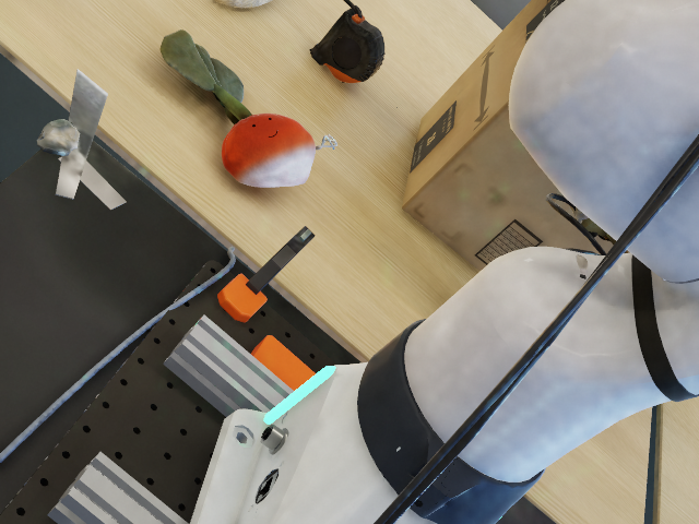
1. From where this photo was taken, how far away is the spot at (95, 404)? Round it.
about 0.68 m
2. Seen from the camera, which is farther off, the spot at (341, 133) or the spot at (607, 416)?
the spot at (341, 133)
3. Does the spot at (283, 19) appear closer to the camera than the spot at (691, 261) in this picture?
no
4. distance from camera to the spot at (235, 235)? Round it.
about 0.95 m
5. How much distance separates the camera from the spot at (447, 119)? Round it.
about 1.22 m
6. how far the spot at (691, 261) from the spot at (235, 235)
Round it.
about 0.52 m
